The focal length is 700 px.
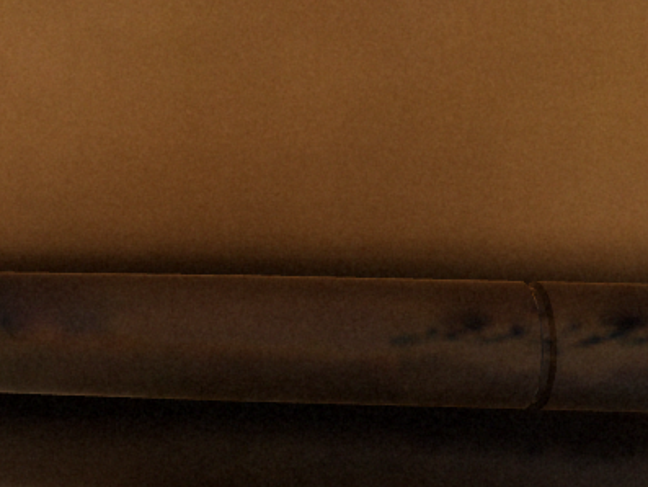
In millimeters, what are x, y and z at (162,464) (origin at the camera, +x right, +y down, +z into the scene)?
(-16, 22, 70)

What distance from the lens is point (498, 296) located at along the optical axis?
66 millimetres

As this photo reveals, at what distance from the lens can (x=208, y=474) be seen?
2.76 inches

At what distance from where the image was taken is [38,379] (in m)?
0.064

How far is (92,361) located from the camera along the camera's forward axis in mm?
63

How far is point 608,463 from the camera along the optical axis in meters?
0.071

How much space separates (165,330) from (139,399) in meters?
0.014

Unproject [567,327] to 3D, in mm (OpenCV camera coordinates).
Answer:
(22, 8, 64)

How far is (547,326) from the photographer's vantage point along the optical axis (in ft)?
0.213

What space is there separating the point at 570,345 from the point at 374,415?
21 mm

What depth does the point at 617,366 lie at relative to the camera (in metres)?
0.064

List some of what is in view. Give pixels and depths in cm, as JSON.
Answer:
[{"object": "black antenna", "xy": [62, 334], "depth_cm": 6.3}]

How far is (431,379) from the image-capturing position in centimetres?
6.4

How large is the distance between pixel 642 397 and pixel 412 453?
0.022m
